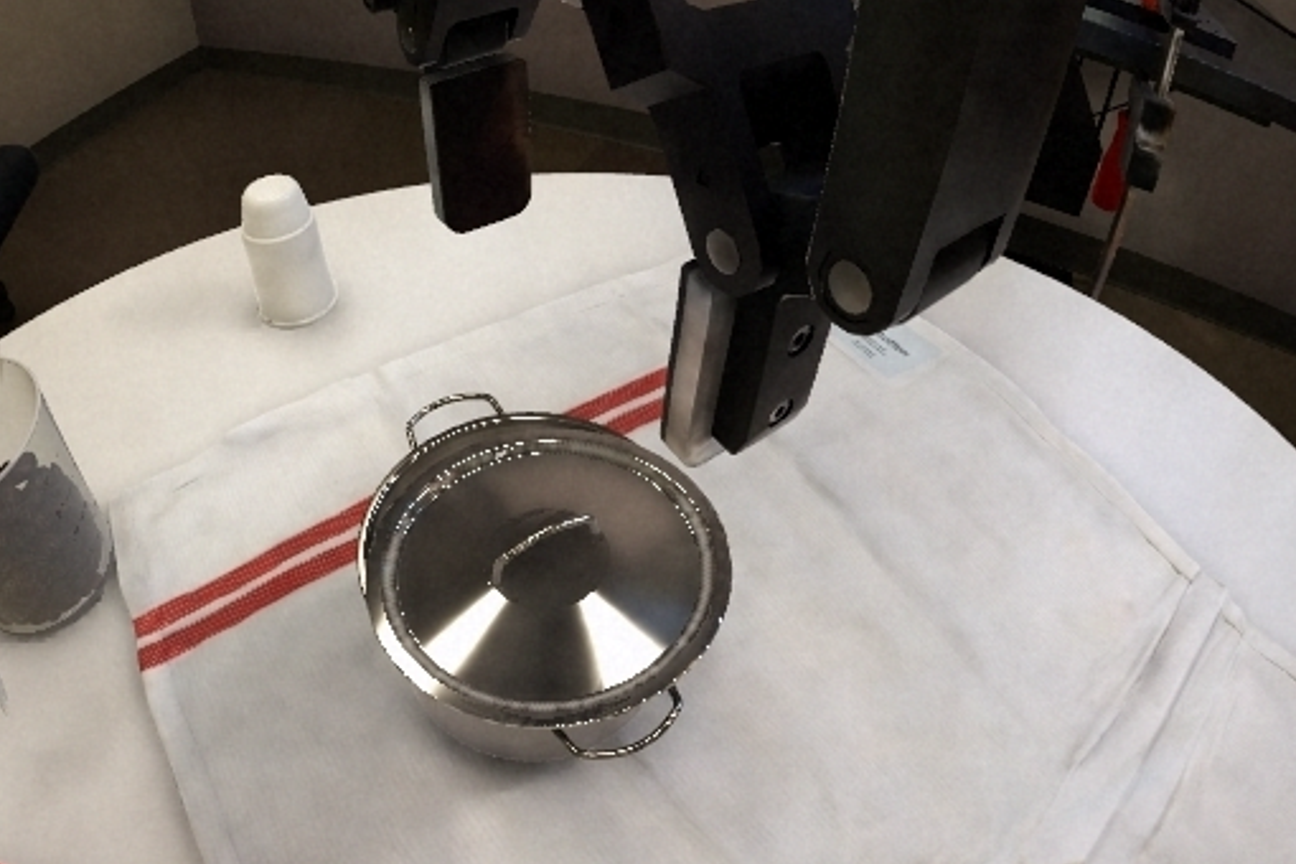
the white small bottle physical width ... 4 cm
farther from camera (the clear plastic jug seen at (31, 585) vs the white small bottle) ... the white small bottle
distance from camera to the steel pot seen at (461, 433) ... 25 cm
